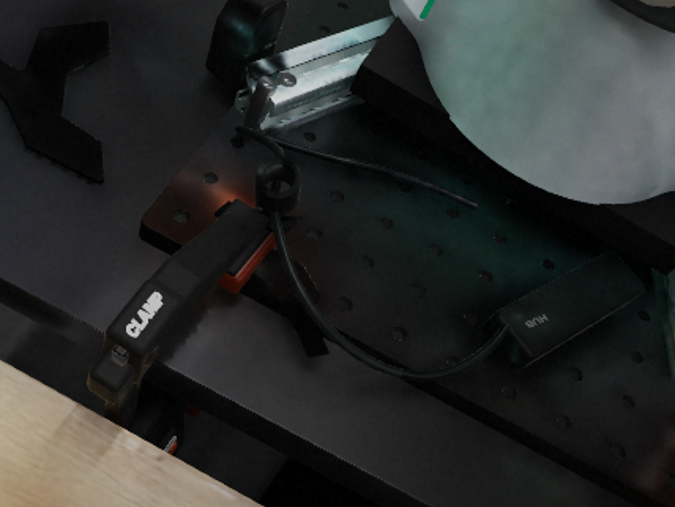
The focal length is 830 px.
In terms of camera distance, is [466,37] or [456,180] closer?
[466,37]

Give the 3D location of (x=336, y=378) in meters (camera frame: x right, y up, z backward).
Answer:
(0.000, -0.050, -0.332)

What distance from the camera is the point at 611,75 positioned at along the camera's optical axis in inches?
12.74

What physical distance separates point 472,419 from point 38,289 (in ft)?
0.582

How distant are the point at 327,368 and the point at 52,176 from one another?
0.456ft

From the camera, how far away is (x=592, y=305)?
0.362 meters

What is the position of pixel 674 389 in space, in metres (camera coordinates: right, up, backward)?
(0.149, -0.060, -0.366)

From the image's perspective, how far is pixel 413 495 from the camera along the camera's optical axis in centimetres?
31.3

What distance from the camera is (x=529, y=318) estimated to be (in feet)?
1.137

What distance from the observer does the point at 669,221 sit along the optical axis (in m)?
0.373

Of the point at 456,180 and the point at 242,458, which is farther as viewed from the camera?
the point at 242,458

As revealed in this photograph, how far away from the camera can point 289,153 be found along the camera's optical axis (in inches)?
14.95

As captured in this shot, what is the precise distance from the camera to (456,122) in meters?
0.367

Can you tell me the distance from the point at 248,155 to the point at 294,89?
36 mm

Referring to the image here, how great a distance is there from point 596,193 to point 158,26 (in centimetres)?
22.9

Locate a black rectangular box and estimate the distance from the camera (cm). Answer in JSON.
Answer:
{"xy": [593, 288], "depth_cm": 36.8}

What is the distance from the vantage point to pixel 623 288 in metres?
0.373

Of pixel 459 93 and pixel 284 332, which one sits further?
pixel 459 93
